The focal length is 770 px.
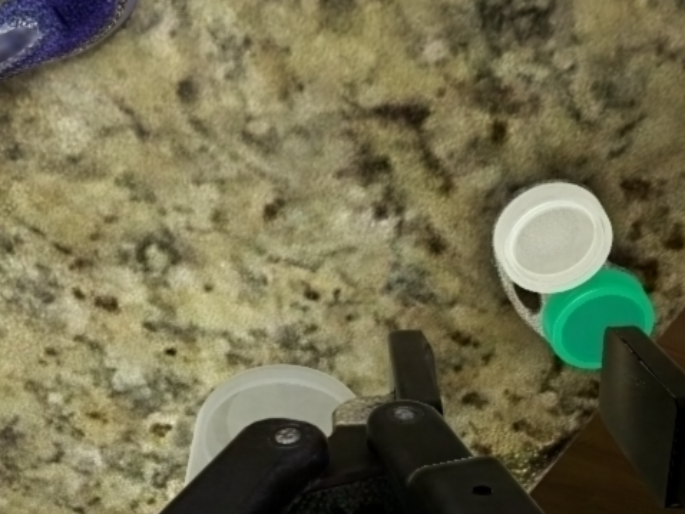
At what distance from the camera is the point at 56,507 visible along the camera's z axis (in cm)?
27.4

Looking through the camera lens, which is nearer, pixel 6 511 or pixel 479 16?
pixel 479 16

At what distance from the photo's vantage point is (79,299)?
23.0cm

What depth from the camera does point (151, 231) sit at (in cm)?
21.9

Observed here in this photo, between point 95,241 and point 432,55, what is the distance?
0.11 meters

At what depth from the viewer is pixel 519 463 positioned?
274mm

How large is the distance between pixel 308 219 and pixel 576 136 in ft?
0.25

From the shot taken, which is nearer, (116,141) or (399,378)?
(399,378)

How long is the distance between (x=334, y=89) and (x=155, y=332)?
94 mm

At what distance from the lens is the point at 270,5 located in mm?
190

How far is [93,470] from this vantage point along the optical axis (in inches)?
10.46

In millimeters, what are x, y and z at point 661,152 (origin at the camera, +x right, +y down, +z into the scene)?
(88, -29, 215)

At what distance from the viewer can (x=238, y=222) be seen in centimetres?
21.9

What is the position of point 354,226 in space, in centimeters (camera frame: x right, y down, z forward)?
(0.3, -0.9, 22.2)

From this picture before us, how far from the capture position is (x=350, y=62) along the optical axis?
19.8 cm

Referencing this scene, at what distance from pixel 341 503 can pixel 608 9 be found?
0.470 ft

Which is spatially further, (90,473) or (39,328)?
(90,473)

